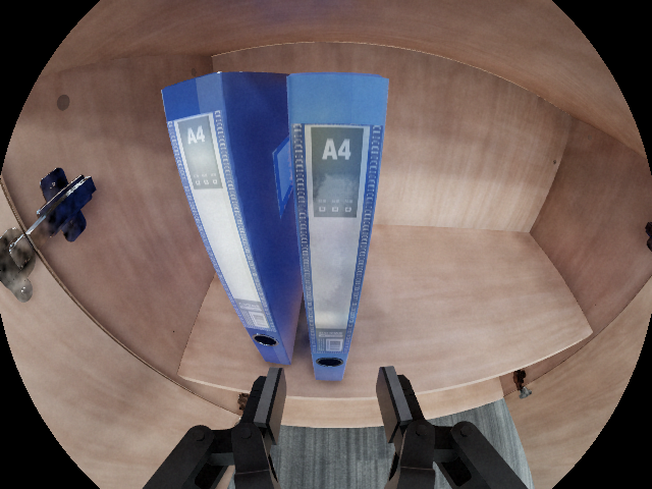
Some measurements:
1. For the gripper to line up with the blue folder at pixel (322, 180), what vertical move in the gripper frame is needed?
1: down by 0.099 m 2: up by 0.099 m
2: up by 0.099 m
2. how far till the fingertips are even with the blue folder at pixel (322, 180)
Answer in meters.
0.012 m
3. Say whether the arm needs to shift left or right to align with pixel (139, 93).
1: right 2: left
2: left
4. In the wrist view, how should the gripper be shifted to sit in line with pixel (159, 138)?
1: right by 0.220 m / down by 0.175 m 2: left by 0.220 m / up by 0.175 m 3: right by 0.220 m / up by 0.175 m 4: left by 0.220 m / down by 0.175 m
2: left by 0.220 m / up by 0.175 m
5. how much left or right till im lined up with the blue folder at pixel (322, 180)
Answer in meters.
left by 0.005 m
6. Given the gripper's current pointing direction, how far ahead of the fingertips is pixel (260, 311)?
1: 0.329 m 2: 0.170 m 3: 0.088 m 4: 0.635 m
3: 0.088 m
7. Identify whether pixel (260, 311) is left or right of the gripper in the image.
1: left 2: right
1: left
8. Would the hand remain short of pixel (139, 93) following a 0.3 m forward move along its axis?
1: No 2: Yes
1: No
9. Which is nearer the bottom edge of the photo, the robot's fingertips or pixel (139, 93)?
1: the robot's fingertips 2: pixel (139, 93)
1: the robot's fingertips
